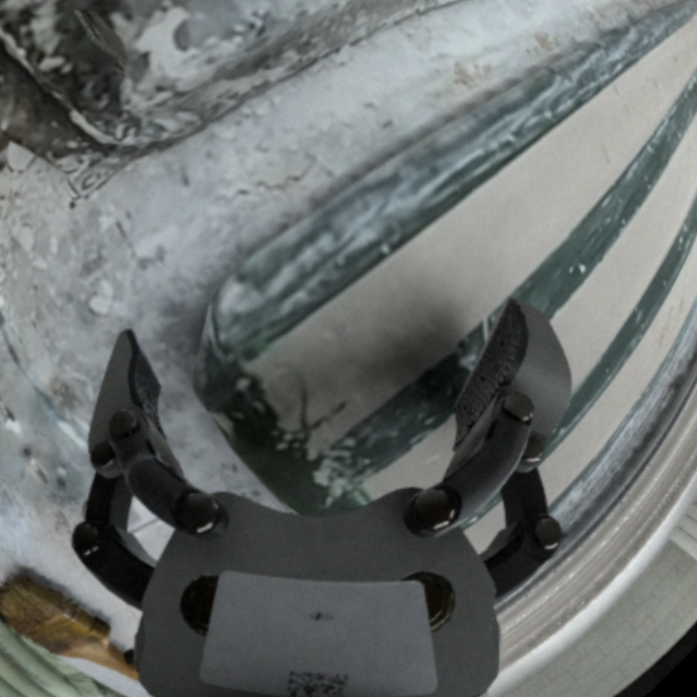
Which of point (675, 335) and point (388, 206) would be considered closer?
point (388, 206)

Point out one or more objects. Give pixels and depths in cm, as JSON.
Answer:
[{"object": "long decorative molding", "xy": [559, 603], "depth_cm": 22.7}, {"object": "wide bristle brush", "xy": [60, 616], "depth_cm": 13.4}]

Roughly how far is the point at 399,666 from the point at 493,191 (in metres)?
0.156

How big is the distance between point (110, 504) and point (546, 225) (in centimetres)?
18.8

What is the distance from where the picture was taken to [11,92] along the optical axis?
0.050 meters

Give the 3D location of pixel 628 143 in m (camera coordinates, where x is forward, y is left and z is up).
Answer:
(0.141, -0.174, 0.113)

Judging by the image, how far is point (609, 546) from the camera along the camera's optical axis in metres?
0.233

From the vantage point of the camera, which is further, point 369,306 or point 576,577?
point 576,577

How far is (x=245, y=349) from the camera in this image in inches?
4.72

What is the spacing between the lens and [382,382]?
133mm

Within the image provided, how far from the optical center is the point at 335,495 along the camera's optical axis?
0.139 meters

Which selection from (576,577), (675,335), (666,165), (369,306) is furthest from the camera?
(576,577)

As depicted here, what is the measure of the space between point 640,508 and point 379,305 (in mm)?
337

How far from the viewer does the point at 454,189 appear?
12.5 centimetres

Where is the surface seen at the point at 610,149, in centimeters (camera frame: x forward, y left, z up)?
(13.8, -15.1, 10.3)

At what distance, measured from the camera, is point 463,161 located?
0.406ft

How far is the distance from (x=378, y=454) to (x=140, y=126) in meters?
0.155

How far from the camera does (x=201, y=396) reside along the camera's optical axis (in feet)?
0.403
